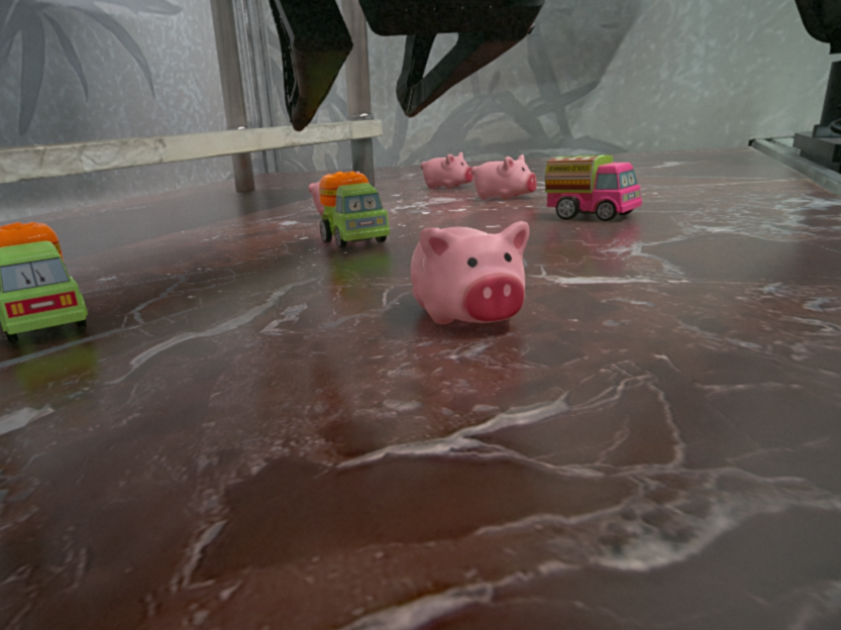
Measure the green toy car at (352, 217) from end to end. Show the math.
True size ≈ 3.9 cm
Endpoints: (347, 172), (356, 242)
Size in the image = sqrt((356 - 347)^2 + (242 - 172)^2) = 71 px
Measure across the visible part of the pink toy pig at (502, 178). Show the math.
True size ≈ 4.1 cm
Endpoints: (475, 186), (530, 171)
Size in the image = sqrt((530 - 475)^2 + (186 - 171)^2) = 57 px
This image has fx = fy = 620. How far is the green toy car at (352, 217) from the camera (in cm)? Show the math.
Depth = focal length * true size / size in the image = 620 * 3.9 / 71 = 34.1 cm
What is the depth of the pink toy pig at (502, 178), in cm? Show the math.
Depth = focal length * true size / size in the image = 620 * 4.1 / 57 = 44.6 cm
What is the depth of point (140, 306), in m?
0.257
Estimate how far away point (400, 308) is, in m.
0.221
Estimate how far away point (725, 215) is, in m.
0.334
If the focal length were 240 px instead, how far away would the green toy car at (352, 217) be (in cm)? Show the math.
Depth = focal length * true size / size in the image = 240 * 3.9 / 71 = 13.2 cm
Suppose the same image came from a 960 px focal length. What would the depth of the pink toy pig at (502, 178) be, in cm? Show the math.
Depth = focal length * true size / size in the image = 960 * 4.1 / 57 = 69.1 cm
